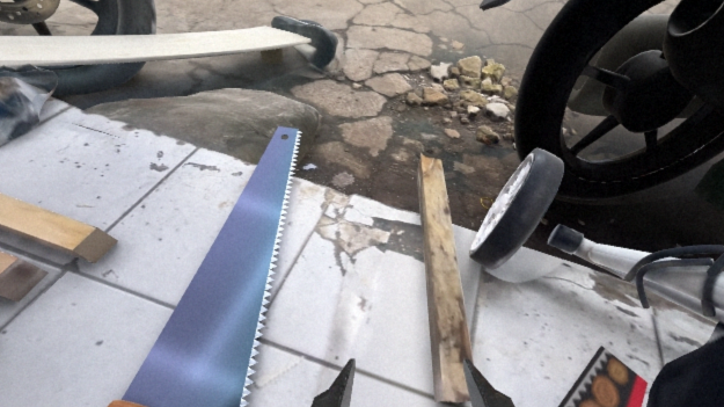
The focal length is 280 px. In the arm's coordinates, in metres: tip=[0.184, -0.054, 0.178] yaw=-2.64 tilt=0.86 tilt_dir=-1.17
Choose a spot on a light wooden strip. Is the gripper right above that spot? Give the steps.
Light wooden strip: pixel (5, 212)
Spot straight below the gripper: (389, 381)
Gap right in the image ≈ -0.375 m
Gap up in the image ≈ 0.138 m
Image right, in the arm's axes = (cos(yaw), sin(yaw)) = (cos(-2.64), sin(-2.64)) = (-0.877, -0.481)
Image up, in the arm's axes = (-sin(yaw), cos(yaw)) = (0.481, -0.877)
Move = gap right × image right + gap up × image up = -0.375 × (-0.877, -0.481) + 0.138 × (0.481, -0.877) = (0.395, 0.059) m
New position = tip + move = (0.184, -0.054) + (0.395, 0.059) = (0.579, 0.005) m
Distance to move = √(0.395² + 0.059²) = 0.399 m
Lined up (within 0.02 m)? 0.399 ≥ 0.02, so no
